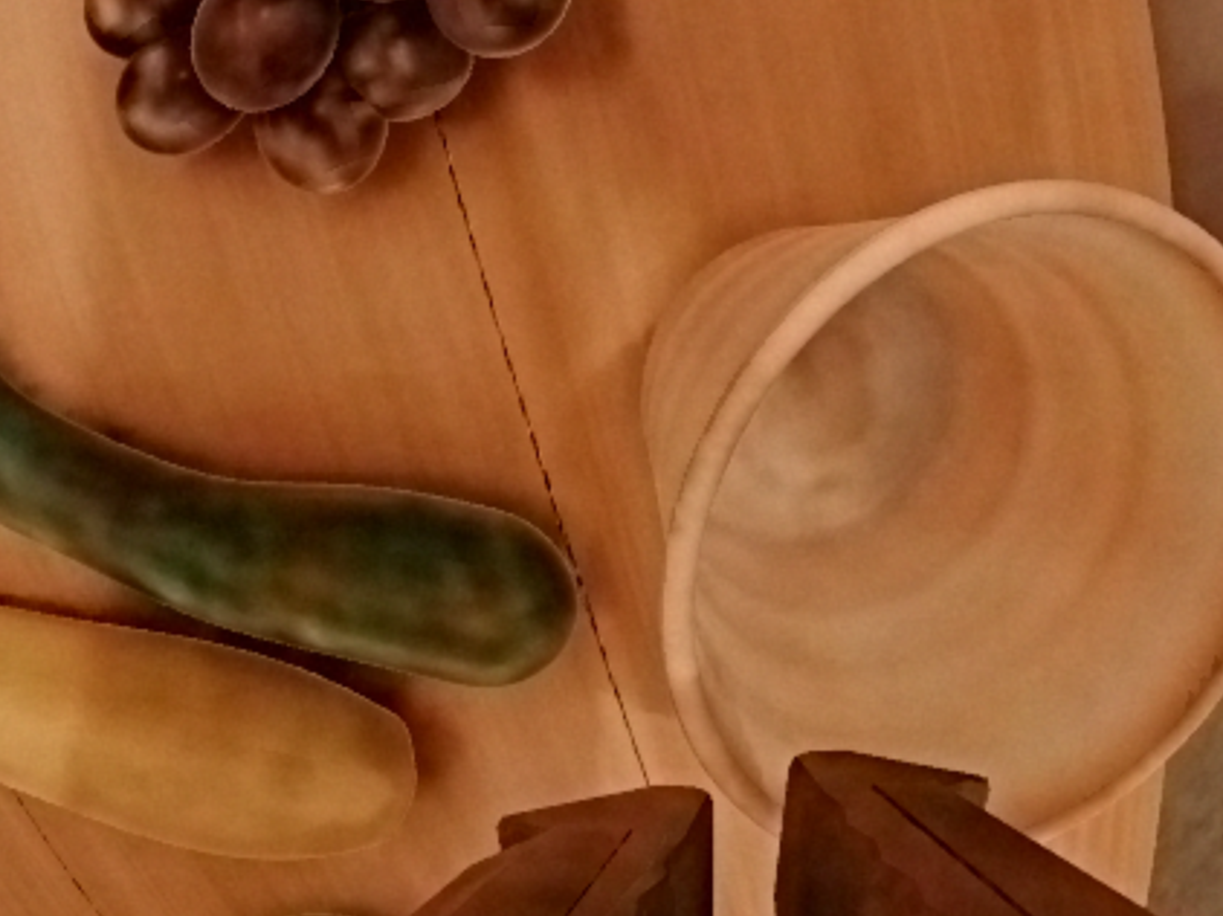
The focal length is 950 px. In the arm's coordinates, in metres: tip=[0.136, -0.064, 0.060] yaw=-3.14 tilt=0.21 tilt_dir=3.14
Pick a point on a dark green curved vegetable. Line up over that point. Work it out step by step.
Dark green curved vegetable: pixel (476, 621)
Spot straight below the gripper: (689, 618)
Offset right in the picture ≈ -0.025 m
Offset up in the picture ≈ -0.028 m
Picture right, in the arm's axes = (cos(yaw), sin(yaw)) = (cos(-3.14), sin(-3.14)) = (-1.000, -0.002)
Picture up, in the arm's axes = (-sin(yaw), cos(yaw)) = (0.002, -1.000)
Move = offset right × picture right + offset up × picture up = -0.025 × (-1.000, -0.002) + (-0.028) × (0.002, -1.000) = (0.025, 0.028) m
New position = tip + move = (0.136, -0.064) + (0.025, 0.028) = (0.161, -0.036) m
Distance to move = √(0.025² + 0.028²) = 0.038 m
Already lined up (within 0.02 m)? 0.038 ≥ 0.02, so no
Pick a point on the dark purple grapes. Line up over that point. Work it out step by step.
Dark purple grapes: pixel (320, 50)
Spot straight below the gripper: (689, 618)
Offset right in the picture ≈ -0.042 m
Offset up in the picture ≈ 0.065 m
Picture right, in the arm's axes = (cos(yaw), sin(yaw)) = (cos(-3.14), sin(-3.14)) = (-1.000, -0.002)
Picture up, in the arm's axes = (-sin(yaw), cos(yaw)) = (0.002, -1.000)
Move = offset right × picture right + offset up × picture up = -0.042 × (-1.000, -0.002) + 0.065 × (0.002, -1.000) = (0.042, -0.065) m
New position = tip + move = (0.136, -0.064) + (0.042, -0.065) = (0.178, -0.129) m
Distance to move = √(0.042² + (-0.065)²) = 0.077 m
Already lined up (within 0.02 m)? 0.077 ≥ 0.02, so no
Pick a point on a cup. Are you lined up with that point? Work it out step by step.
Cup: pixel (946, 436)
Spot straight below the gripper: (689, 618)
Offset right in the picture ≈ 0.072 m
Offset up in the picture ≈ -0.009 m, ignoring height (the point only appears above the landing spot because of the viewpoint)
Picture right, in the arm's axes = (cos(yaw), sin(yaw)) = (cos(-3.14), sin(-3.14)) = (-1.000, -0.002)
Picture up, in the arm's axes = (-sin(yaw), cos(yaw)) = (0.002, -1.000)
Move = offset right × picture right + offset up × picture up = 0.072 × (-1.000, -0.002) + (-0.009) × (0.002, -1.000) = (-0.072, 0.009) m
New position = tip + move = (0.136, -0.064) + (-0.072, 0.009) = (0.064, -0.055) m
Distance to move = √((-0.072)² + 0.009²) = 0.073 m
Lined up (within 0.02 m)? 0.073 ≥ 0.02, so no
